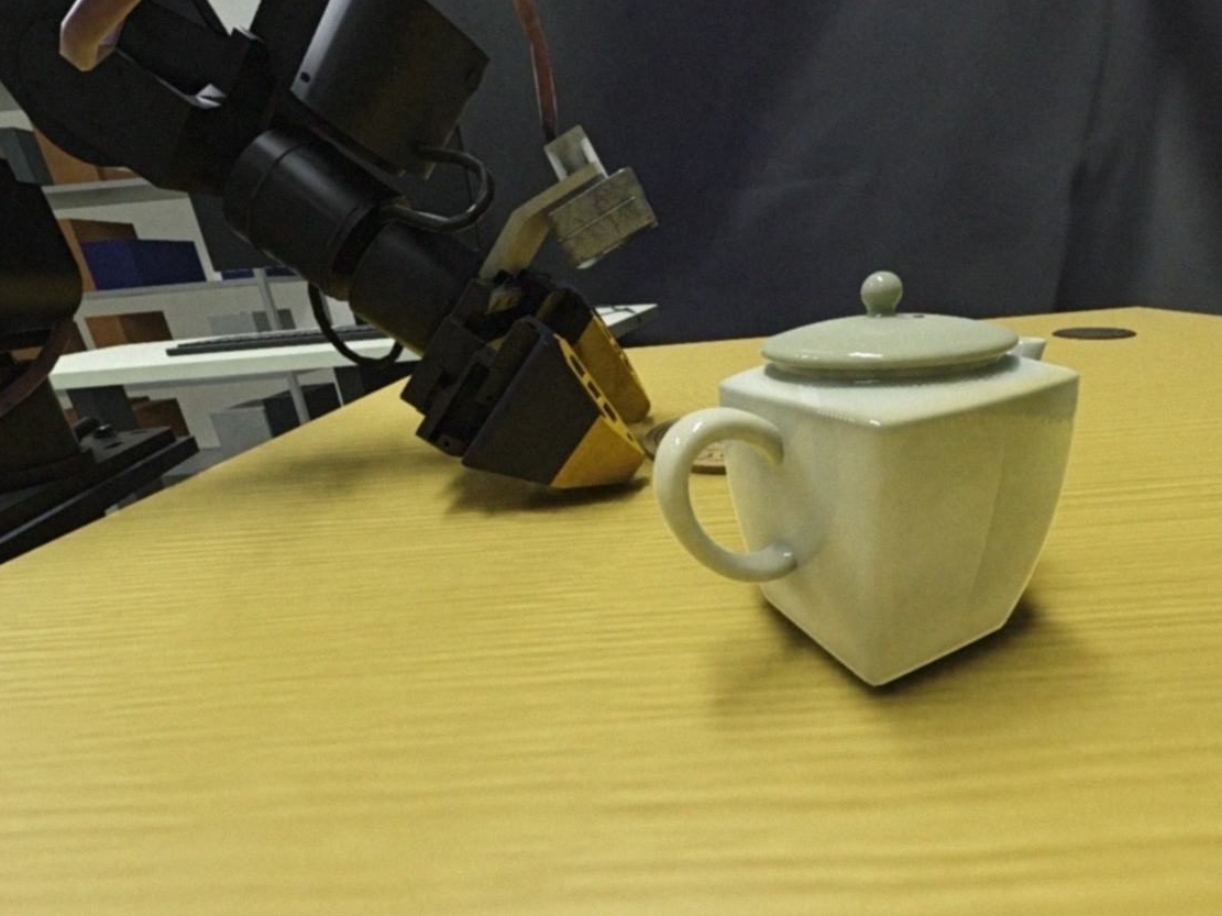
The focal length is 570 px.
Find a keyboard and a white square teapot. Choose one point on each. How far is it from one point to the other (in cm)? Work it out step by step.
Keyboard: pixel (293, 340), depth: about 94.1 cm
White square teapot: pixel (824, 479), depth: about 10.7 cm
Difference in the image plane: about 69.7 cm
Depth difference = 94.1 - 10.7 = 83.4 cm
Straight-line distance = sqrt(difference in the image plane^2 + depth difference^2) = sqrt(69.7^2 + 83.4^2) = 108.7 cm
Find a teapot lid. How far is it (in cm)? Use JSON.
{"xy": [838, 350], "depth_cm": 10.7}
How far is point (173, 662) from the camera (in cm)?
15.6
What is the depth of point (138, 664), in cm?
15.6
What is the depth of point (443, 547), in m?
0.208
